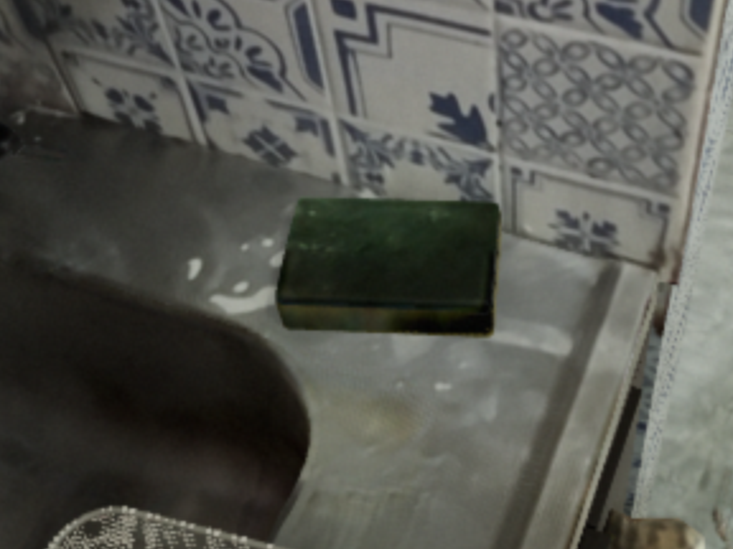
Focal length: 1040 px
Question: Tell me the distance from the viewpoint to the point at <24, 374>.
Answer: 67.5 centimetres

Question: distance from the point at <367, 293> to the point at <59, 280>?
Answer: 17.5 centimetres

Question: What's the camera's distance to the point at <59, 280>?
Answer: 56.4 centimetres

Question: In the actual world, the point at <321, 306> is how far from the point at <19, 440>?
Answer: 28.2 centimetres

